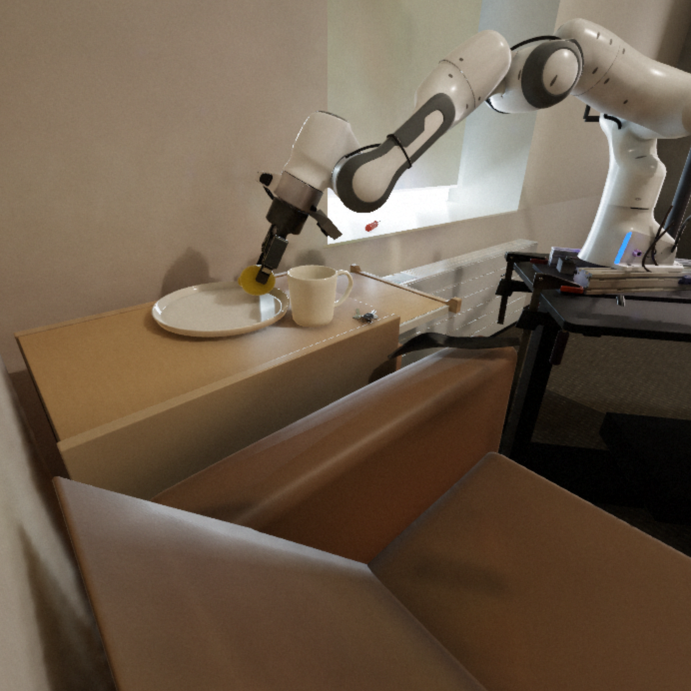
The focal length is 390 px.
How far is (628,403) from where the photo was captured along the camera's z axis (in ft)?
5.861

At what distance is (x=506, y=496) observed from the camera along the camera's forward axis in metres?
0.735

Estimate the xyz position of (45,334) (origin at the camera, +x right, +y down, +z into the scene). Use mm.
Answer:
(-526, -21, 699)

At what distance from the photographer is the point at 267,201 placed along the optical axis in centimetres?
104.0

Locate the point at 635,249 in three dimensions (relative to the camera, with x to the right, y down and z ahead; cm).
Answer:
(68.5, -22.8, 89.4)

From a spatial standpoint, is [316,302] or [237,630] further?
[316,302]

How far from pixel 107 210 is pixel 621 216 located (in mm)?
1137

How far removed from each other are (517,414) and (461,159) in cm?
159.4

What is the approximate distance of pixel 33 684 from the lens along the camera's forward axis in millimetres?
172

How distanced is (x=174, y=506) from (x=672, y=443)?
146.3 centimetres

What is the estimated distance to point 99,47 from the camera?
0.707 m

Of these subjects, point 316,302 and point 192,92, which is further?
point 192,92

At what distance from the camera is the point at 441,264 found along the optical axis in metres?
1.612

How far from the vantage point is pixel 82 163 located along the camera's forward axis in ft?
2.475

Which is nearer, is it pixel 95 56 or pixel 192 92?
pixel 95 56

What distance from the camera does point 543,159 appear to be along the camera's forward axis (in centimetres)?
200.9

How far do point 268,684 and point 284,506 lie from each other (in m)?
0.226
